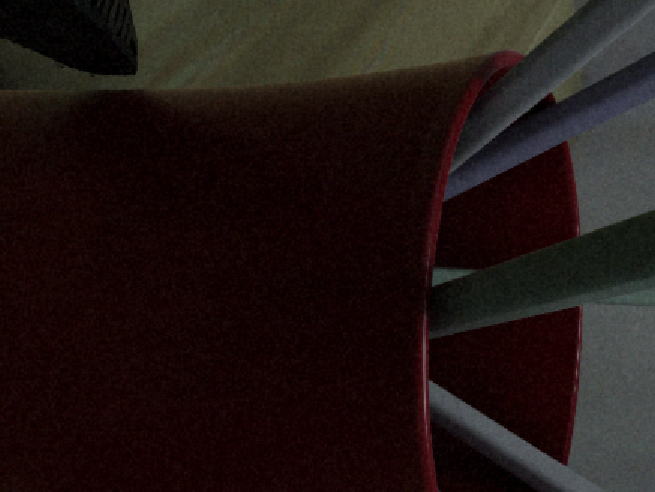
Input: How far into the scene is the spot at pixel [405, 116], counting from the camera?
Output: 135 millimeters
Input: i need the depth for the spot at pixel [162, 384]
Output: 141 millimeters
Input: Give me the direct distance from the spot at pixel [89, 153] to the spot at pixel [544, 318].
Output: 99 millimeters
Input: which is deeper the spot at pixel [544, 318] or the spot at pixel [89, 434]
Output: the spot at pixel [544, 318]
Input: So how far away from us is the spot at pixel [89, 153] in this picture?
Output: 159 millimeters
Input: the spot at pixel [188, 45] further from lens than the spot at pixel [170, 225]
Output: yes
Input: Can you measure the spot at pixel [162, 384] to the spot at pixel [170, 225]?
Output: 23 millimeters
